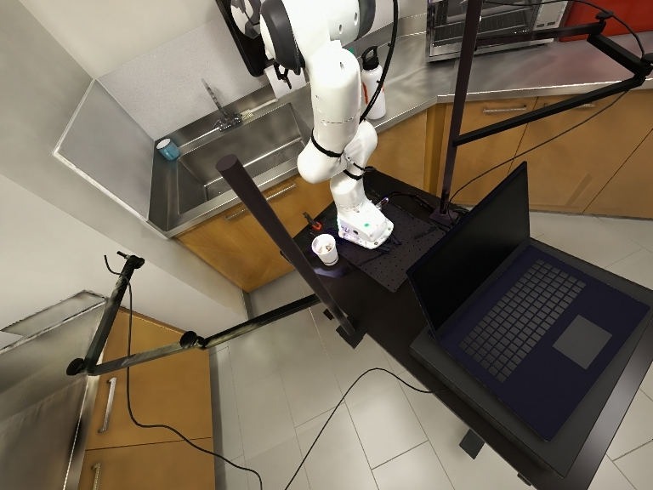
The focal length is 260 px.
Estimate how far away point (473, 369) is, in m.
0.604
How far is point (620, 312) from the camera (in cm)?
59.3
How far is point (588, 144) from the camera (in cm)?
120.8
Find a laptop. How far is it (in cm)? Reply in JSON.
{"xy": [485, 294], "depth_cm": 68.9}
